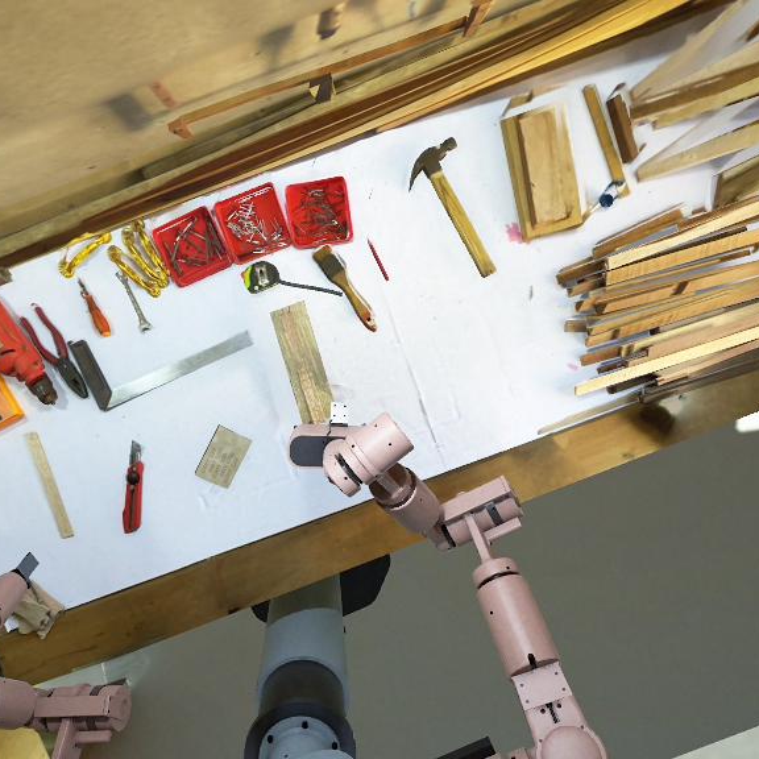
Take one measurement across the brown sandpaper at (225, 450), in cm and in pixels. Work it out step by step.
True size ≈ 10.4 cm
Opposite edges: (210, 482), (235, 432)
Size in pixels = √((235 − 210)² + (482 − 432)²) = 56 px
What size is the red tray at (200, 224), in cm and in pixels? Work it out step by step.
True size ≈ 11.7 cm
Opposite edges: (177, 217), (205, 278)
Size in pixels = √((205 − 177)² + (278 − 217)²) = 67 px
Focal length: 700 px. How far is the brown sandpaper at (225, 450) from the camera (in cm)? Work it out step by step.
Depth = focal length × true size / size in pixels = 700 × 10.4 / 56 = 130.0 cm
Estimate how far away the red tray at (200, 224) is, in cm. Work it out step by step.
Depth = focal length × true size / size in pixels = 700 × 11.7 / 67 = 122.2 cm
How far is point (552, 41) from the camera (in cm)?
124.6
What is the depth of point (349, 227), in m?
1.272
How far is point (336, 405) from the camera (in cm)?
110.5
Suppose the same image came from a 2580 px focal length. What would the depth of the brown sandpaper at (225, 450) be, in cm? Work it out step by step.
Depth = focal length × true size / size in pixels = 2580 × 10.4 / 56 = 479.1 cm
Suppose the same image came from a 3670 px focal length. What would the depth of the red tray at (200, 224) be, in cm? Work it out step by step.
Depth = focal length × true size / size in pixels = 3670 × 11.7 / 67 = 640.9 cm
